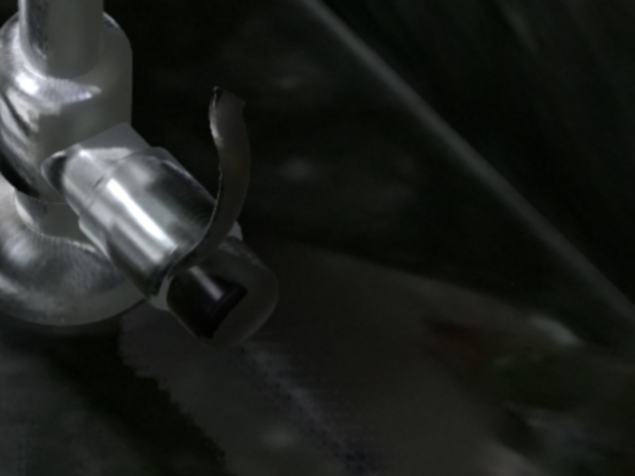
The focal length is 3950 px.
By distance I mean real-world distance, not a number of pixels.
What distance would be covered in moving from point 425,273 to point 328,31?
0.244ft

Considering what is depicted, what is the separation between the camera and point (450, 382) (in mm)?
905

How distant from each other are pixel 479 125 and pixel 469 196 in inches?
0.66

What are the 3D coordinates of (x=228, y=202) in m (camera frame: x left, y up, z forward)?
(0.019, 0.008, 0.829)

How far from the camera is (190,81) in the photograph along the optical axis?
3.118 feet

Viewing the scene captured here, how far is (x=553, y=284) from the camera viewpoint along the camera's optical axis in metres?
0.923

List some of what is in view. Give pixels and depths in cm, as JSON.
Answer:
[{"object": "tap fitting", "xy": [243, 291], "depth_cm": 84.8}, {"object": "chrome tap", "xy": [68, 75], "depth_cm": 85.8}]

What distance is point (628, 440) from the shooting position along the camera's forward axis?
0.899 m

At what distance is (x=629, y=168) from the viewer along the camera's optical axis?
35.01 inches

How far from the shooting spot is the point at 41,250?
0.904 meters

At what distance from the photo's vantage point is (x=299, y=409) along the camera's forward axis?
0.898 m

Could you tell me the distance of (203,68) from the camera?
953 mm

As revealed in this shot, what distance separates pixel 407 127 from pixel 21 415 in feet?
0.404

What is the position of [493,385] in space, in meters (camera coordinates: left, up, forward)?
(-0.040, -0.034, 0.905)
